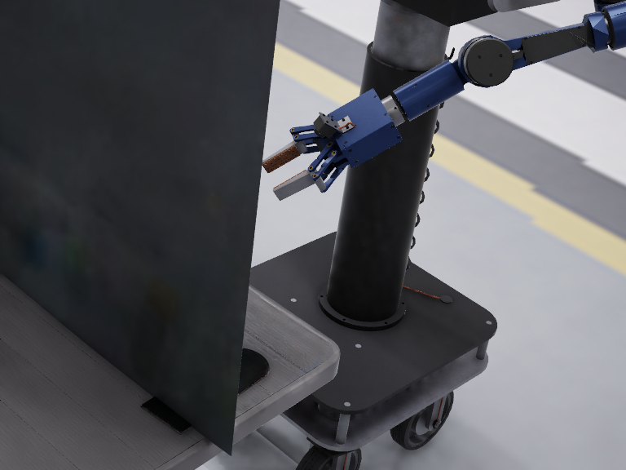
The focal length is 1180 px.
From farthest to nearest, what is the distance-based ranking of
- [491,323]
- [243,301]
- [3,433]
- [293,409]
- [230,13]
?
[491,323]
[293,409]
[3,433]
[243,301]
[230,13]

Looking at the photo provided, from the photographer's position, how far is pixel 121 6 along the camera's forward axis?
1.484 metres

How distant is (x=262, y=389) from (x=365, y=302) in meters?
0.747

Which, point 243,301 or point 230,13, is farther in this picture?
point 243,301

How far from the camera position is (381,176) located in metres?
2.319

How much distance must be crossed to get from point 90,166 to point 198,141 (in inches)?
9.55

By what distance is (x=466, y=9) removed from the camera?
6.798ft

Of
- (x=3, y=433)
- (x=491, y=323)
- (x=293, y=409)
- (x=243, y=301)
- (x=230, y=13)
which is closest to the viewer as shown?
(x=230, y=13)

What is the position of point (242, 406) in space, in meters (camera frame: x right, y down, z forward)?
(-0.103, 0.251, 1.724)

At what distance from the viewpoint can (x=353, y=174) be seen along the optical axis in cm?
236.2

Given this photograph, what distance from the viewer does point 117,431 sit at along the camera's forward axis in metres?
1.648

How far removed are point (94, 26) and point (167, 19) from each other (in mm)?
150

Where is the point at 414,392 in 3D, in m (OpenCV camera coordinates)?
(0.215, 0.333, 2.502)

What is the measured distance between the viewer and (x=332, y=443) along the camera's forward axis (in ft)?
7.663

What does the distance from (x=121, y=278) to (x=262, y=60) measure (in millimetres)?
469

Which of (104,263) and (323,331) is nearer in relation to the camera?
(104,263)

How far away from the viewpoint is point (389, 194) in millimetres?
2339

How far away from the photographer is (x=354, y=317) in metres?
2.504

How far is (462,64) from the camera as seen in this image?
1.571m

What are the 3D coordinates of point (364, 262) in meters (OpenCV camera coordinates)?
(0.107, 0.056, 2.429)

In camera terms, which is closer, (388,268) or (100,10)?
(100,10)

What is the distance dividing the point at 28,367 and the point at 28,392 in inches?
2.23

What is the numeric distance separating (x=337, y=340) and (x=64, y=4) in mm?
1104
